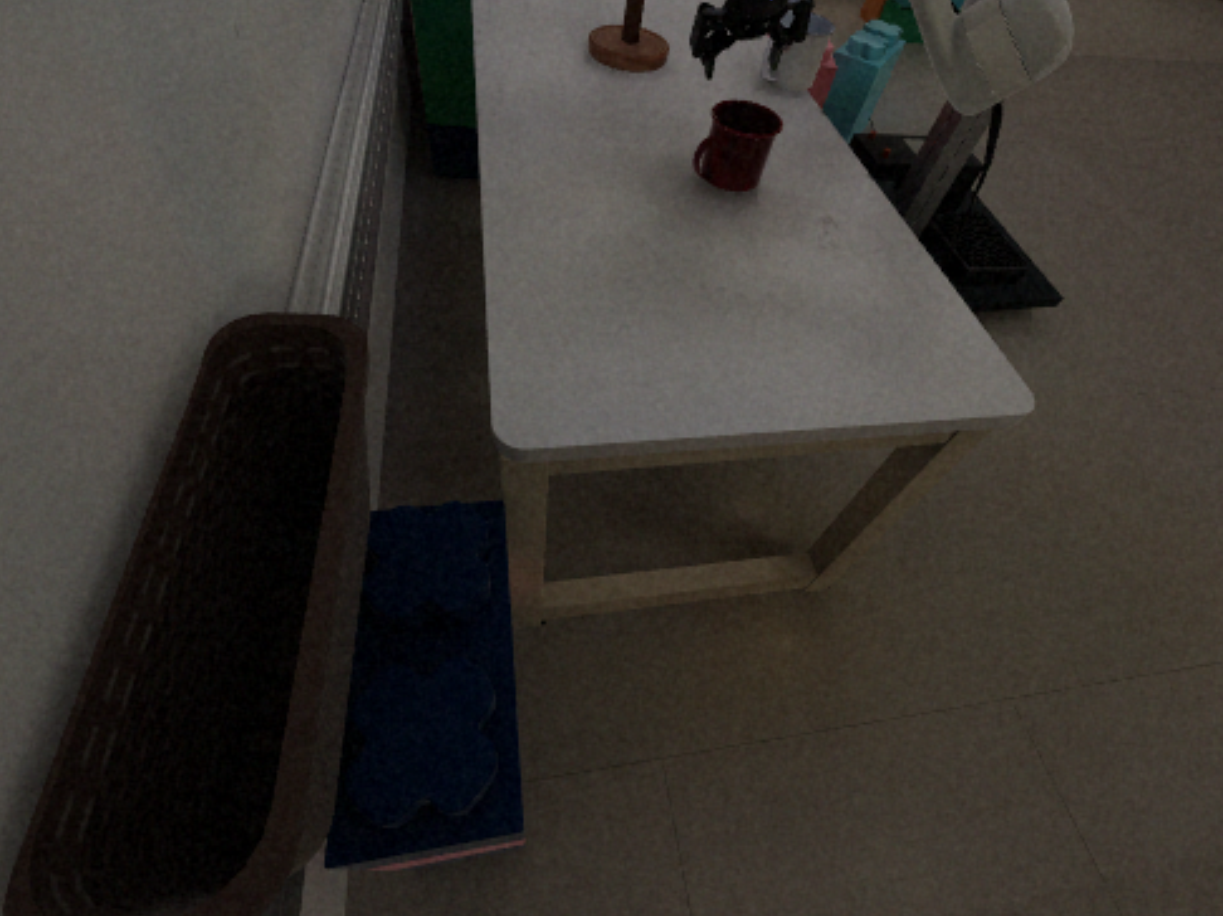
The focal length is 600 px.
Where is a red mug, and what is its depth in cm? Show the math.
Location: (746, 139)
Edges: (720, 188), (753, 103)
Size in pixels = √((753 - 720)² + (188 - 103)²) = 91 px
Actual size ≈ 12.8 cm
Distance from the camera = focal length × actual size / size in pixels = 600 × 12.8 / 91 = 84.4 cm
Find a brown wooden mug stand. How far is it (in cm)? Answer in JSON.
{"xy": [625, 44], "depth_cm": 107.8}
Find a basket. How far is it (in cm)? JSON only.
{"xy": [167, 695], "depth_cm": 34.5}
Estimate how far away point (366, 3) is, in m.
1.205
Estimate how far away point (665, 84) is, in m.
1.052
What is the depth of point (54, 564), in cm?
30.0
